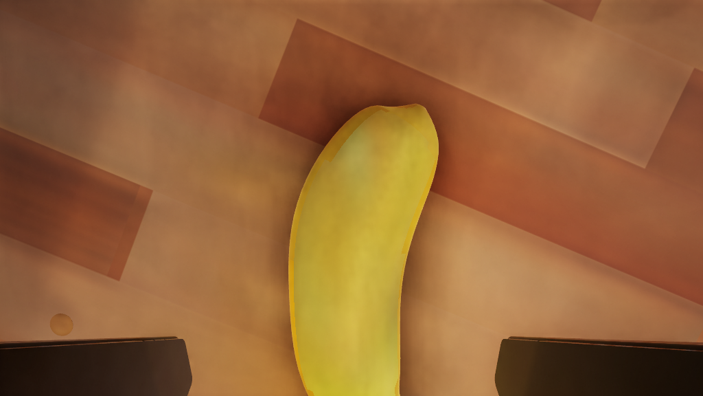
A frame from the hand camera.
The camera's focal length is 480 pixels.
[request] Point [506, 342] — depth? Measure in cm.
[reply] 9.1 centimeters.
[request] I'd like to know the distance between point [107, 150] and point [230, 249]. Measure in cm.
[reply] 4.6 centimeters.
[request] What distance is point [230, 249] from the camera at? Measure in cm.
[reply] 14.3 centimeters.
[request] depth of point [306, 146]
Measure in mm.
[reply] 139 millimeters.
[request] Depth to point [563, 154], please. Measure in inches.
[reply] 5.5 inches.
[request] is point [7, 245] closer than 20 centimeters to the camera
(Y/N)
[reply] Y.
